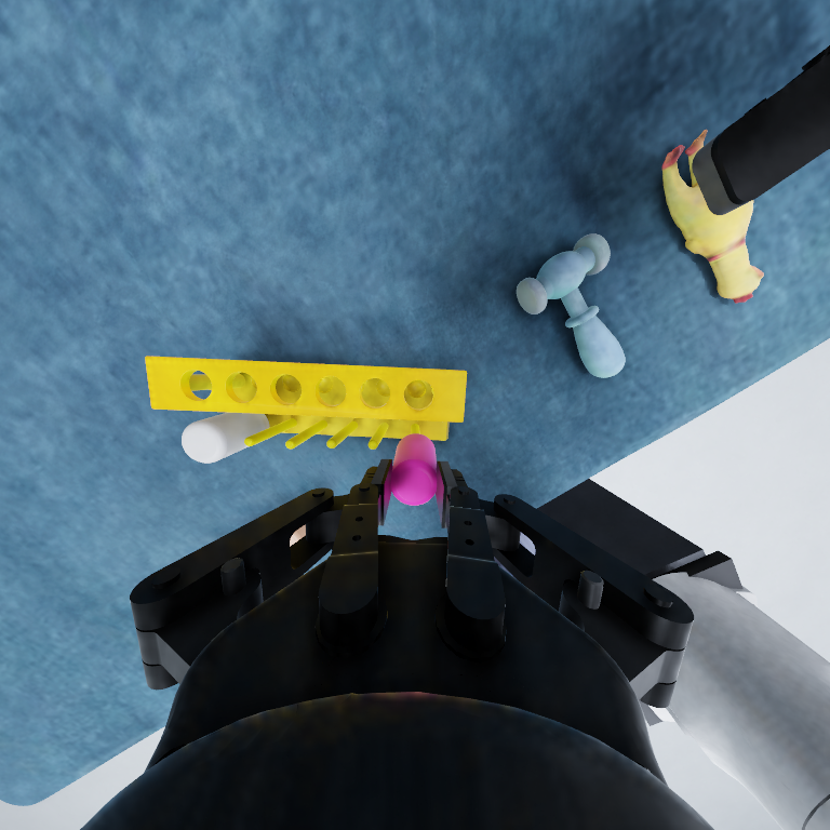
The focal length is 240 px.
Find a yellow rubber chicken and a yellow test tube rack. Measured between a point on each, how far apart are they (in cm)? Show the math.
Yellow rubber chicken: pixel (683, 205), depth ≈ 21.5 cm
Yellow test tube rack: pixel (389, 415), depth ≈ 17.5 cm
Difference across the image ≈ 32.0 cm
Depth difference = 21.5 - 17.5 = 4.0 cm
Distance = √(difference across the image² + depth difference²) = √(32.0² + 4.0²) = 32.2 cm
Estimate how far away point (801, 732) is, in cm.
18.0
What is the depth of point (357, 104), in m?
0.216
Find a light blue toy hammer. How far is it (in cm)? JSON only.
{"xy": [564, 280], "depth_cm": 20.9}
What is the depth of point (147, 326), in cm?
25.0
